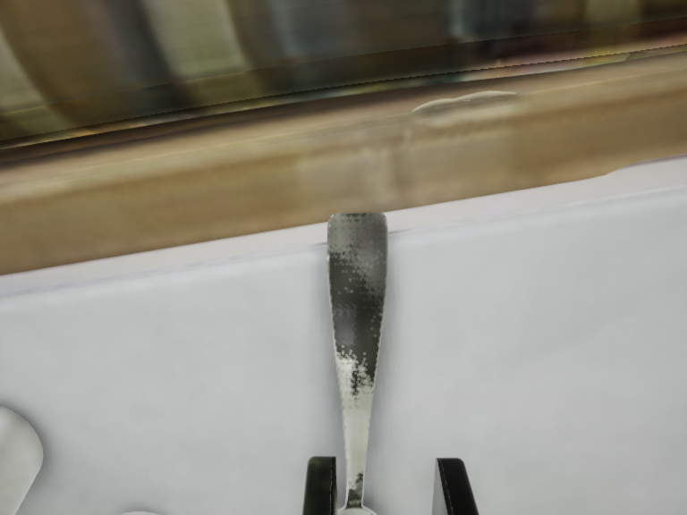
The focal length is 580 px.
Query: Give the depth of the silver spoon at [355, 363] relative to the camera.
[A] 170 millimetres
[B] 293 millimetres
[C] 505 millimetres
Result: [A]
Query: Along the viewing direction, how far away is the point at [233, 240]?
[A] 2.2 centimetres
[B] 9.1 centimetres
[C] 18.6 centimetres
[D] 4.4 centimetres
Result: [C]
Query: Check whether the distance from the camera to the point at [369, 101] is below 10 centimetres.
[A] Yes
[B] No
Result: [B]
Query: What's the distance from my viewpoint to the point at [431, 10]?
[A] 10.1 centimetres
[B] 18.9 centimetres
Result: [B]
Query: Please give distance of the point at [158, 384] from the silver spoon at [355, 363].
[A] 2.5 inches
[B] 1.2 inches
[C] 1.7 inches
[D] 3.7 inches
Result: [A]
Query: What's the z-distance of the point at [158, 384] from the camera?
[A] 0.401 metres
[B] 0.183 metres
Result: [B]
